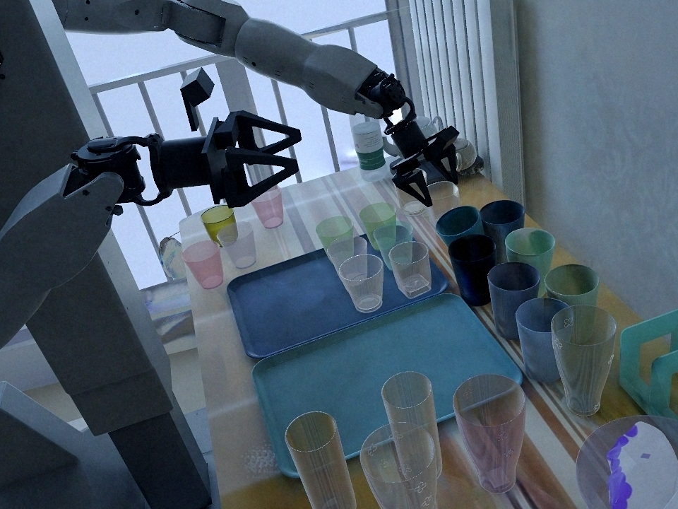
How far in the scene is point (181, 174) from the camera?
79.9cm

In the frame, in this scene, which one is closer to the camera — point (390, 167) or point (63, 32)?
point (63, 32)

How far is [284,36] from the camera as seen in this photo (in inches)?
52.82

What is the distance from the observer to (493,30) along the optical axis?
1279 mm

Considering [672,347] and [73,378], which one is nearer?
[672,347]

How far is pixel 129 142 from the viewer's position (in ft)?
2.59

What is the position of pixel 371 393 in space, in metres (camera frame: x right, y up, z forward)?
(0.050, -0.209, 1.032)

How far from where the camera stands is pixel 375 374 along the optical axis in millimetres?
1064

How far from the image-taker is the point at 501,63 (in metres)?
1.32

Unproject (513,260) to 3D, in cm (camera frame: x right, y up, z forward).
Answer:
(28.3, -1.0, 109.1)

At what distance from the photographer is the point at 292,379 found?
43.02 inches

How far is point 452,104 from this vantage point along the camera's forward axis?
5.526 feet

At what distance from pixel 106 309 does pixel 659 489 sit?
90.1 centimetres

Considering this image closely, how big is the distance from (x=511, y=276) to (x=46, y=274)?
66.4 cm

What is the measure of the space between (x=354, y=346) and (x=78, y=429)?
73.8 cm

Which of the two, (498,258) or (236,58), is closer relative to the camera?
(498,258)

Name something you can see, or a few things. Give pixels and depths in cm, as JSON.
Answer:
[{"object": "clear round glass", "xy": [364, 282], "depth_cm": 113.8}, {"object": "tall pink glass", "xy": [494, 460], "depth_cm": 79.0}]

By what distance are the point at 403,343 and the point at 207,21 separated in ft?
2.51
